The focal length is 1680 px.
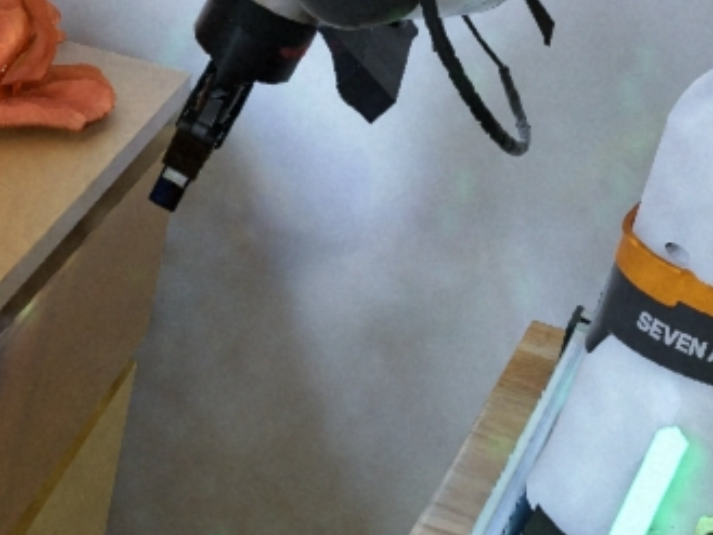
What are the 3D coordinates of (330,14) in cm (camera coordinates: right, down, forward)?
(-1.5, -14.3, 95.1)

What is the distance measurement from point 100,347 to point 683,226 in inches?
26.25

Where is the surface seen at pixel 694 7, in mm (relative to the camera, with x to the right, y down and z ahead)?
(278, -214, 1401)

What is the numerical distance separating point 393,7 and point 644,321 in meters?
0.26

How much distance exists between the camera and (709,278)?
762 millimetres

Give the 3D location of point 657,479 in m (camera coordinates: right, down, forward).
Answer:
(0.139, 0.098, 0.776)

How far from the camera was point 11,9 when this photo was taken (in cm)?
120.2

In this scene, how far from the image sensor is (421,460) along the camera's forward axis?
1592 millimetres

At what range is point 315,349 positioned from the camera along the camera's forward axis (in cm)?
156.8

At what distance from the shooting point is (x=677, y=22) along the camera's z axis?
4.619ft

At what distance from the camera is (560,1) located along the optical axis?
55.76 inches

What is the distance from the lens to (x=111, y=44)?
58.73 inches

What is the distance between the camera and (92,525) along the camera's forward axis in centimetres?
152.2

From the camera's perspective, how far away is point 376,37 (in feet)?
3.65

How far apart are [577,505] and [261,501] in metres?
0.85

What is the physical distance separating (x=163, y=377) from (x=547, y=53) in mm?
481

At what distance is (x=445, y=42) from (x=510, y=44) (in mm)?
518
